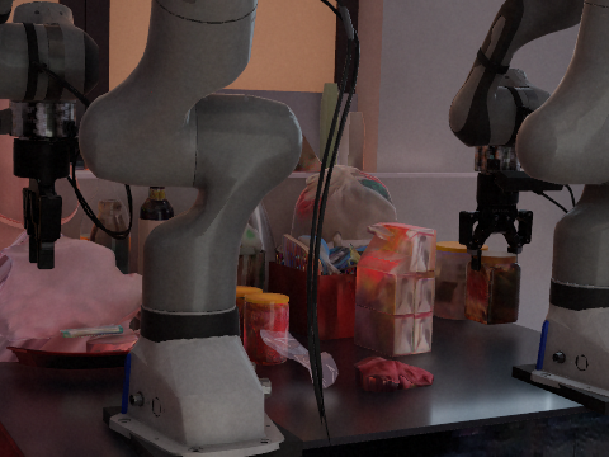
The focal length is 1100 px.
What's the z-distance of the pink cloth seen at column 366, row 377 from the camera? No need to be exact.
1.5 m
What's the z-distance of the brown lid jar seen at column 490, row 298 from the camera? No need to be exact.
1.9 m
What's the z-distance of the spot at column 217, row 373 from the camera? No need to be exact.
1.2 m
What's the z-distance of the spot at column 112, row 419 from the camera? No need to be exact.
1.3 m
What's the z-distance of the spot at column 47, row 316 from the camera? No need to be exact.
1.6 m
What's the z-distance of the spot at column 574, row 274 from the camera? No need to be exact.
1.5 m
